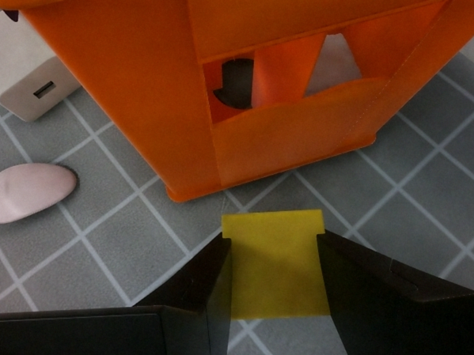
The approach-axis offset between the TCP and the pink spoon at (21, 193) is 2.0 inches.
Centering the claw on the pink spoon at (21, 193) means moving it 4.9 inches left and 0.1 inches up.
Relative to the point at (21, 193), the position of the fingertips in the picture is lower.
